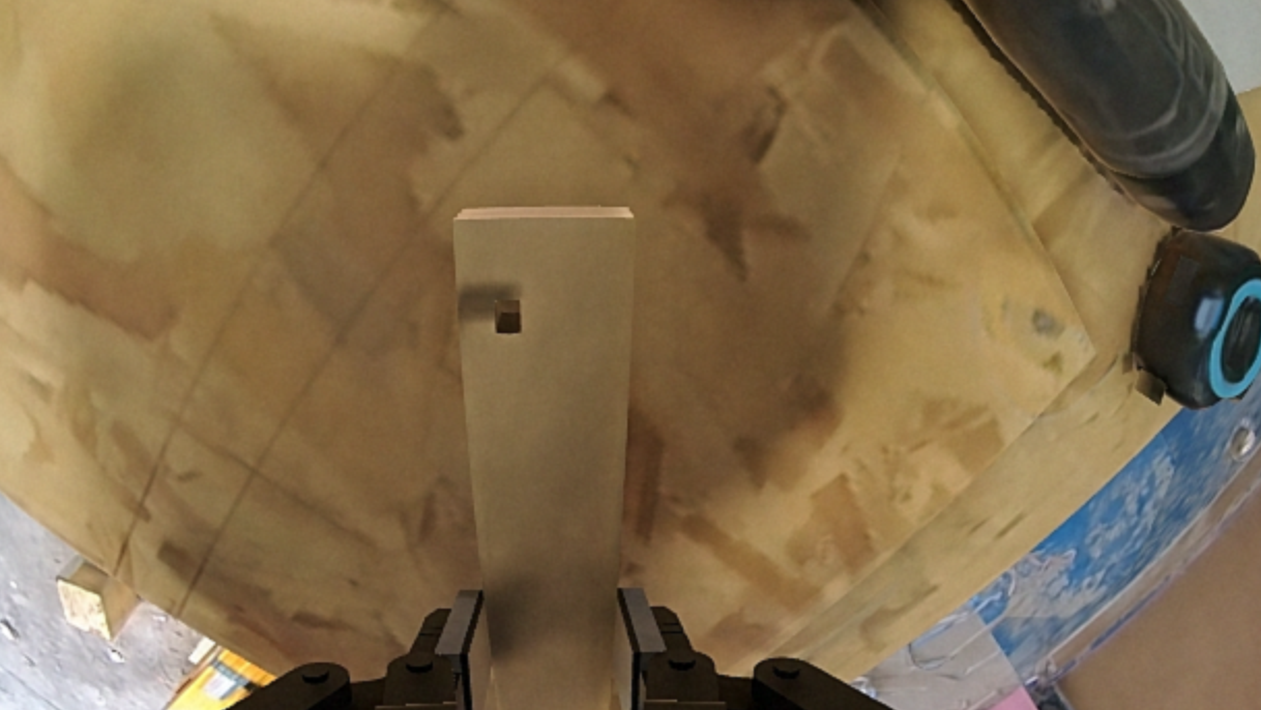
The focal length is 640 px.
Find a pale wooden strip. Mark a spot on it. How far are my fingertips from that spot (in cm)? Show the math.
Where the fingertips would meet: at (551, 636), depth ≈ 14.8 cm
Pale wooden strip: at (568, 429), depth ≈ 12.1 cm
Forward = object depth - fingertip depth = 12.1 - 14.8 = -2.7 cm
Right of the fingertips ≈ 0.4 cm
Down from the fingertips ≈ -4.8 cm
Total distance = √(forward² + right² + down²) = √((-2.7)² + 0.4² + (-4.8)²) = 5.5 cm
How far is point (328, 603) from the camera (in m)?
0.217
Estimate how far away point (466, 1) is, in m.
0.127
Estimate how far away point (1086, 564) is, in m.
1.357
